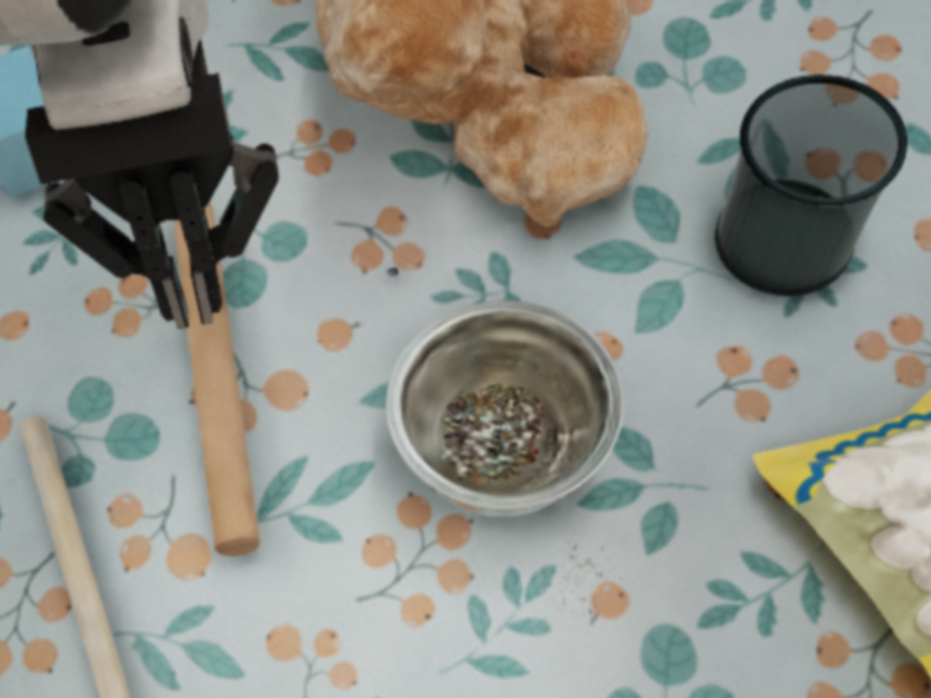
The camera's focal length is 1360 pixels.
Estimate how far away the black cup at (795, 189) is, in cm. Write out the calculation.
True size ≈ 13.0 cm
Edges: (744, 283), (856, 81)
Apparent size = √((856 − 744)² + (283 − 81)²) = 231 px
Depth = focal length × true size ÷ apparent size = 1360 × 13.0 ÷ 231 = 76.5 cm
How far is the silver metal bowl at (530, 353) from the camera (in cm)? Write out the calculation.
True size ≈ 13.4 cm
Edges: (425, 483), (583, 325)
Apparent size = √((583 − 425)² + (483 − 325)²) = 223 px
Depth = focal length × true size ÷ apparent size = 1360 × 13.4 ÷ 223 = 81.7 cm
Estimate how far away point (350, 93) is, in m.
0.818
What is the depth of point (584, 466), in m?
0.752
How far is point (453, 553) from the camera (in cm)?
80.6
